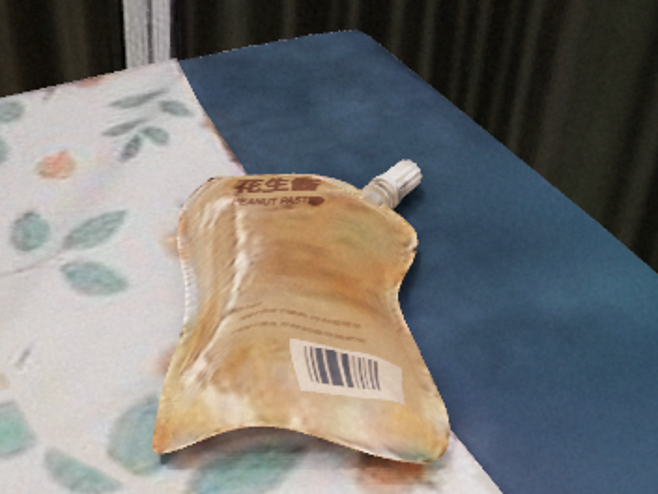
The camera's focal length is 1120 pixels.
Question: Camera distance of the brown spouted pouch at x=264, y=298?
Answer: About 451 mm from the camera.

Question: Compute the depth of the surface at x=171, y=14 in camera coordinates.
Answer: Maybe 1036 mm.

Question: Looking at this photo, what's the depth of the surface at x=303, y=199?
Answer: Around 511 mm.

